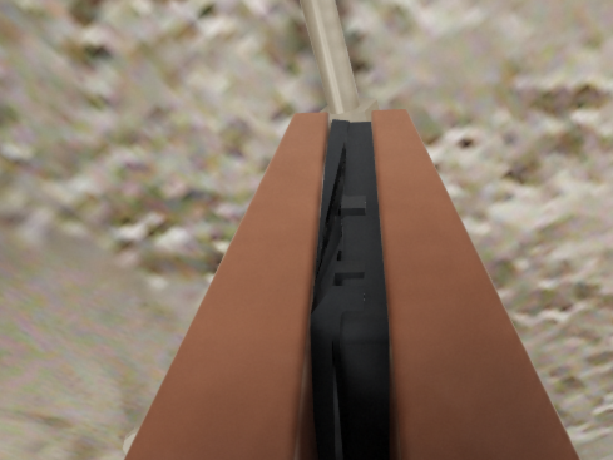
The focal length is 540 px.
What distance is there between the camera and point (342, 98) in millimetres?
96

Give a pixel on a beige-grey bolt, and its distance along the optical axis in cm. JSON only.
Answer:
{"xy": [335, 63], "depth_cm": 9.3}

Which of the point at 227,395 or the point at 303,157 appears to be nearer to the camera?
the point at 227,395

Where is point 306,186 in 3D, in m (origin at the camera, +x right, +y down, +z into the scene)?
(0.000, -0.004, 0.047)

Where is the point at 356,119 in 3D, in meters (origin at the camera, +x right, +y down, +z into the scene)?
(0.009, -0.020, 0.095)

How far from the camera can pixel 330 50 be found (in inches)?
3.63

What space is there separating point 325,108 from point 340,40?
0.048ft

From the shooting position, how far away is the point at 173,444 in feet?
0.084

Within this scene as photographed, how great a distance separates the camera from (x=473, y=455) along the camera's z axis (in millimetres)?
23

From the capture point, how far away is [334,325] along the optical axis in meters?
0.033

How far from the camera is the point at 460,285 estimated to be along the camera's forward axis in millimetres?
33

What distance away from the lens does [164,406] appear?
0.090 ft

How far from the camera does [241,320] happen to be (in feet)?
0.107

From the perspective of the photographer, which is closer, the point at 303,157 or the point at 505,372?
the point at 505,372
